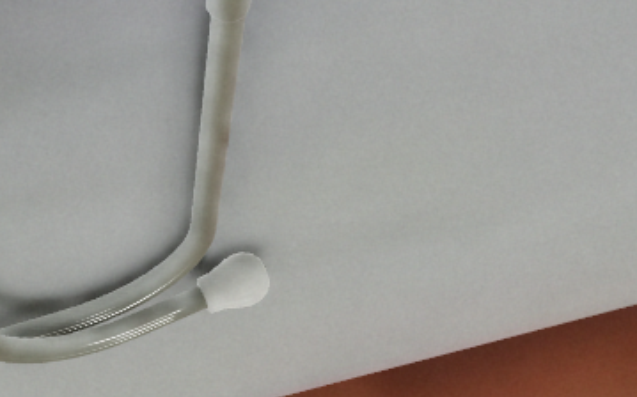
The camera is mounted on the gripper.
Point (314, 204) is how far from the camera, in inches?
11.0in

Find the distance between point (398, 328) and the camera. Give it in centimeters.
36.6cm

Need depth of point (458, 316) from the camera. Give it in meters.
0.372m

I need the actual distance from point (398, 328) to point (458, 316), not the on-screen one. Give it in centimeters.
1.7cm

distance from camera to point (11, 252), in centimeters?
25.7cm

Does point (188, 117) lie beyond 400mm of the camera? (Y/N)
N

